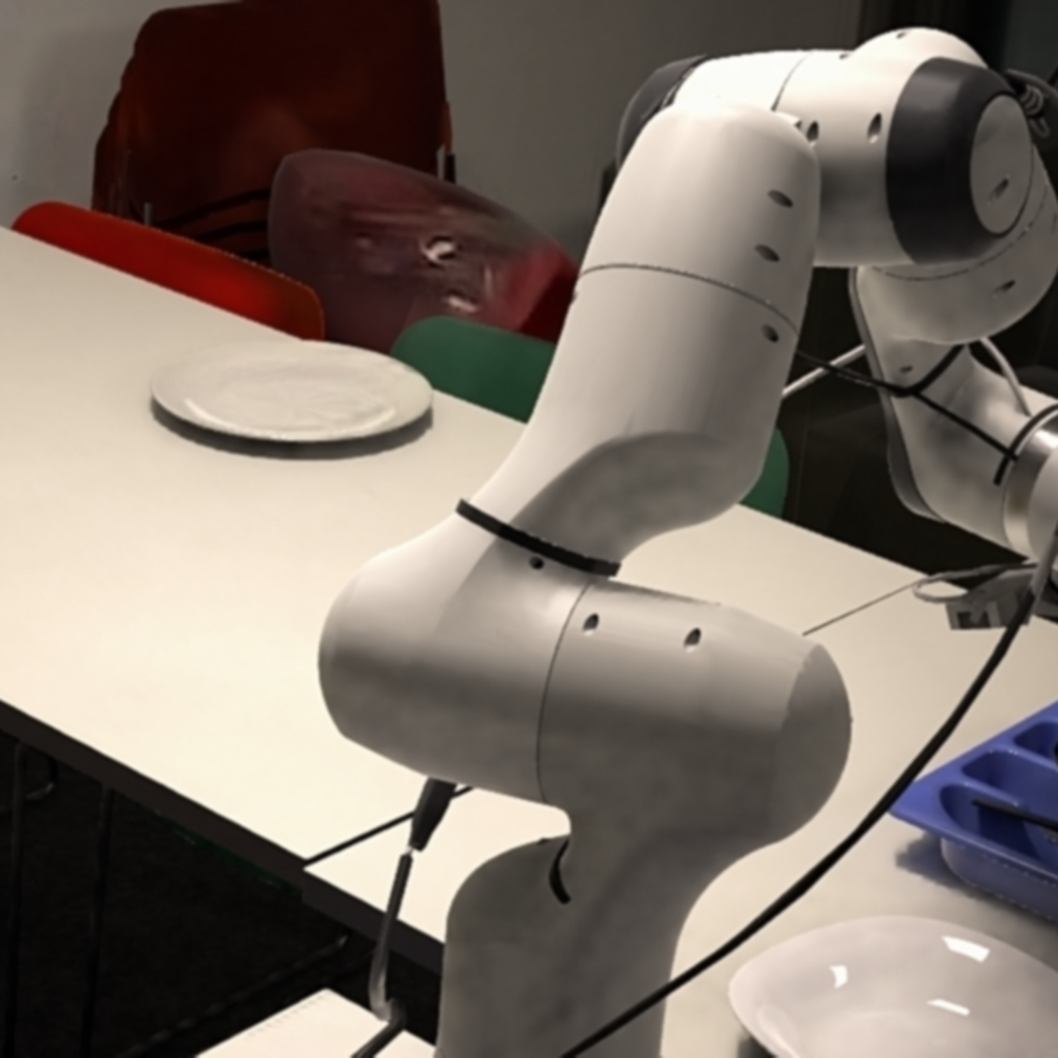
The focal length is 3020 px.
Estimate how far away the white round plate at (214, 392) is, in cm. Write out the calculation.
Physical size ≈ 26.3 cm
Opposite edges: (150, 390), (433, 390)
Apparent size = 433 − 150 = 283 px
Depth = focal length × physical size ÷ apparent size = 3020 × 26.3 ÷ 283 = 280.7 cm
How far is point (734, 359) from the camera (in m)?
1.410
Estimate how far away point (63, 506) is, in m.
2.572
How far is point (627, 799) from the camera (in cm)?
136.8
